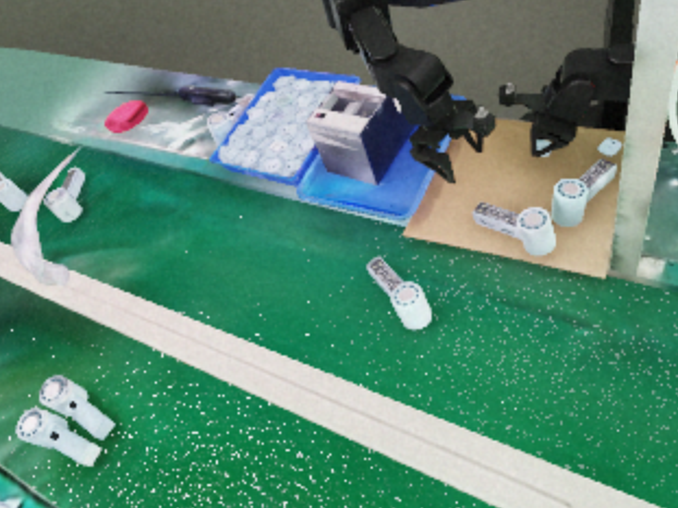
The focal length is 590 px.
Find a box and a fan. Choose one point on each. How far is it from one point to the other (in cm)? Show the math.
Box: pixel (358, 127), depth ≈ 106.4 cm
Fan: pixel (49, 432), depth ≈ 98.0 cm
Gap in the image plane ≈ 73.4 cm
Depth gap = 106.4 - 98.0 = 8.4 cm
Distance = √(gap in the image plane² + depth gap²) = √(73.4² + 8.4²) = 73.9 cm
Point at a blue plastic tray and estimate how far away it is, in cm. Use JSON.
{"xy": [400, 184], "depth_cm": 114.5}
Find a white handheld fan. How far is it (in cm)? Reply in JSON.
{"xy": [406, 295], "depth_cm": 93.8}
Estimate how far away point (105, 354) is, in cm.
110.9
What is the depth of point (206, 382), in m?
1.015
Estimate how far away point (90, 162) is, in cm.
148.7
